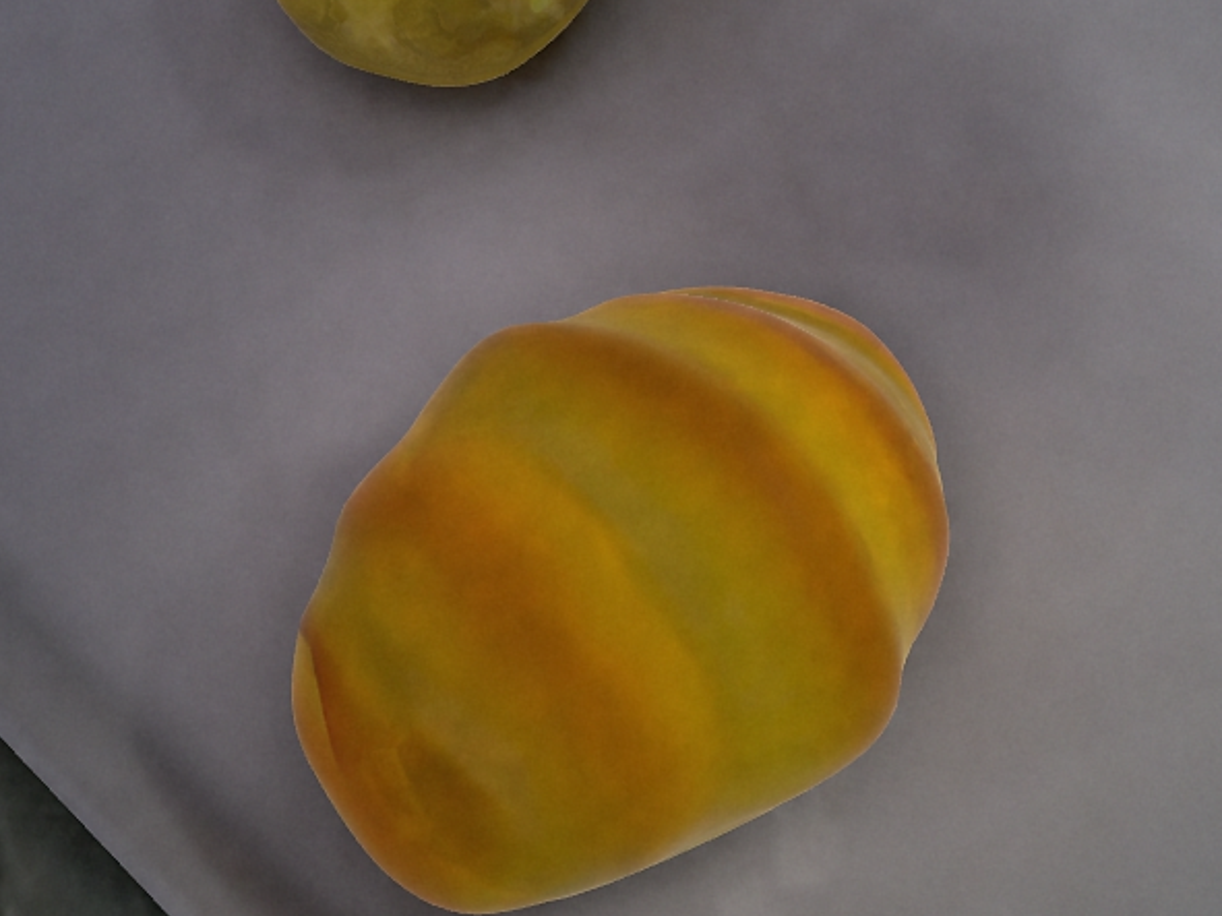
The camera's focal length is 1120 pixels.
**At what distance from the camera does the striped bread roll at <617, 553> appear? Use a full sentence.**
The scene depth at the striped bread roll at <617, 553> is 11.4 centimetres.

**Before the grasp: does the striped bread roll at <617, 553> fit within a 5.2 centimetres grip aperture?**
no

